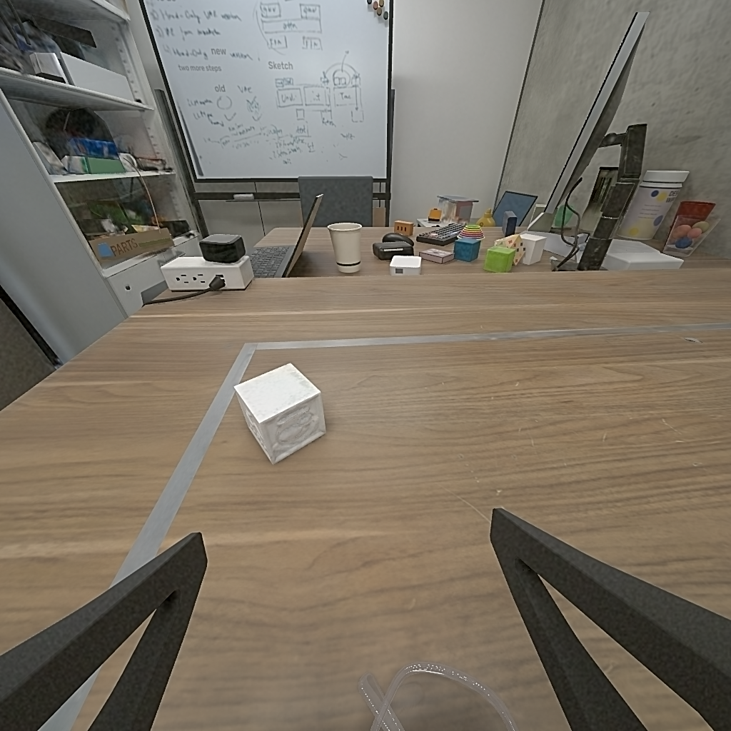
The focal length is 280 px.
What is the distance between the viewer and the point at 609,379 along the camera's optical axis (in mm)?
325

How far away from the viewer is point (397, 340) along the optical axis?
15.48 inches

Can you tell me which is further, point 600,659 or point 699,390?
point 699,390

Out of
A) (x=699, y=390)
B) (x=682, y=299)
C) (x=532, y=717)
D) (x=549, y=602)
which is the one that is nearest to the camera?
(x=549, y=602)

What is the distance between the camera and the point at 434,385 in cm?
31.6

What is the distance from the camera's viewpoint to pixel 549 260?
0.820 metres

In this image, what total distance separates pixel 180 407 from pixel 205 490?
0.111m

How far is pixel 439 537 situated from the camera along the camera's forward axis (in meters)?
0.190

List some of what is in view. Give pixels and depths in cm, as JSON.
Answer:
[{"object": "clear container", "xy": [684, 244], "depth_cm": 83.5}, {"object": "white power strip", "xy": [178, 275], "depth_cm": 51.6}, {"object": "black keyboard", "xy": [448, 238], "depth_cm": 97.7}, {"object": "white wipes canister", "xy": [664, 182], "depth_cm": 92.8}, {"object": "monitor", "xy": [609, 88], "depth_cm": 65.2}, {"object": "white block", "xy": [283, 396], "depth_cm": 22.6}]

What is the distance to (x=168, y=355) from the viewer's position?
365 mm

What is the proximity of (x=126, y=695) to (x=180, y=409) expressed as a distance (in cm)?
25.9

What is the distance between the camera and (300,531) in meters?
0.193

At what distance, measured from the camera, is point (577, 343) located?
15.29 inches

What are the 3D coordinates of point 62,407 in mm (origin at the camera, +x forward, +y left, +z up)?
(289, 311, -44)

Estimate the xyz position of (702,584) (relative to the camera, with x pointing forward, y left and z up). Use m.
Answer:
(0.169, -0.203, -0.132)

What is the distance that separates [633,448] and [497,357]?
0.511ft

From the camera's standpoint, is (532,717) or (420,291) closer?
(532,717)

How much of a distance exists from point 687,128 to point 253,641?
1656 mm
